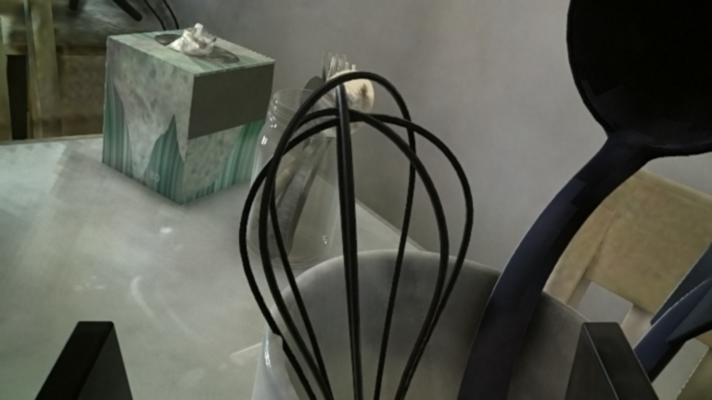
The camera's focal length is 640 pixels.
1. Along the viewing direction, how far away is the wooden chair near (35, 23)? (in cm) Round it.
98 centimetres
2. camera to the tissue near (192, 42) distance pls
(in cm) Round it.
59 centimetres
3. Taking depth into account, what's the distance between the black wire whisk near (430, 323) and the wooden chair near (35, 23)? (in cm) Round it.
100 centimetres
4. How much is the distance from the spot at pixel (30, 93) to the tissue near (192, 42)? (in cm) Round it.
69 centimetres
5. I want the depth gap: how far behind the black wire whisk near (430, 323) is the spot at pixel (240, 49)? (in cm) Round it.
47 centimetres
6. depth from camera for the spot at pixel (122, 235)
(in cm) Round it.
54 centimetres
7. Range to the spot at pixel (705, 43)? (in cm) Round it.
24 centimetres
